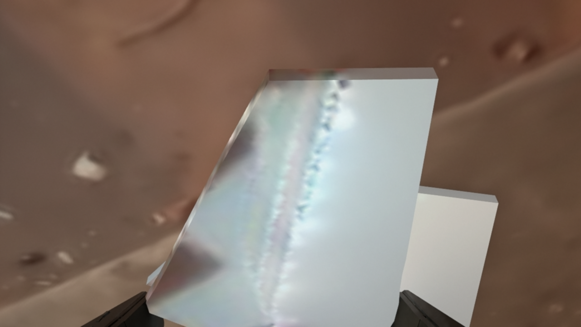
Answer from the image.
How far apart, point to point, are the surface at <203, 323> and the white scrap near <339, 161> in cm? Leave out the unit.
4.8
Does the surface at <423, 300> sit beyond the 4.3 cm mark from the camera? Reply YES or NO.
YES
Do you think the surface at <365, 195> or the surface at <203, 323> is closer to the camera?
surface at <365, 195>
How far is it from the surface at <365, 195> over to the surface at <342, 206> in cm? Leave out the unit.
0.4
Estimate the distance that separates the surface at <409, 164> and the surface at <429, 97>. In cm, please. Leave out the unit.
1.2
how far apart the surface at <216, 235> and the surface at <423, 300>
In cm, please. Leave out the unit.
4.0
